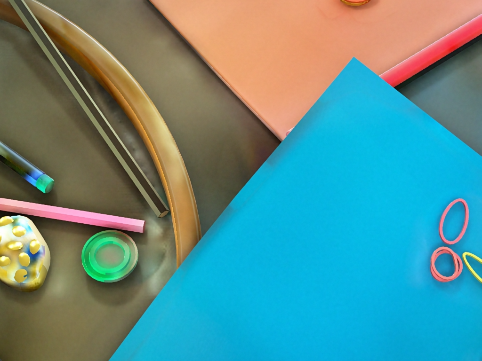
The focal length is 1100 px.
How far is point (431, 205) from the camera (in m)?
0.617
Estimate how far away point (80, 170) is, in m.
0.640
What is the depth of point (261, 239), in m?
0.590
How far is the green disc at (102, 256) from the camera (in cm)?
59.8
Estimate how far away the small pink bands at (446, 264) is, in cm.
62.9
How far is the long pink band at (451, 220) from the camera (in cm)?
65.2
